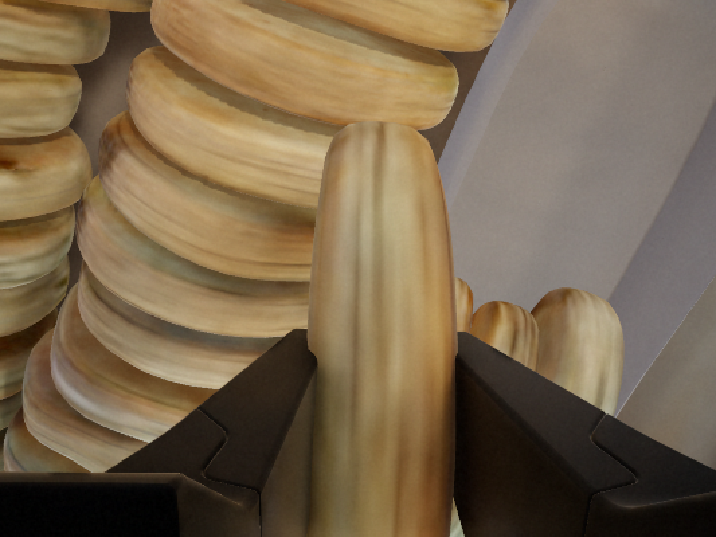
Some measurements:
- Looking at this photo, is the loose cookie at (382, 173) farther from the camera than the point at (486, 418)? (Y/N)
- Y
- Looking at this photo, is the point at (392, 167) farther from the camera than the point at (74, 175)? (Y/N)
- N
- Looking at this photo, is the point at (378, 312) farther from the camera than the point at (262, 181)? (Y/N)
- N
- Looking at this photo, is the point at (194, 28) farther from the camera than the point at (585, 525)? (Y/N)
- Y
- What's the distance between the point at (262, 181) and the loose cookie at (382, 173)? (Unit: cm)
- 9.7 cm
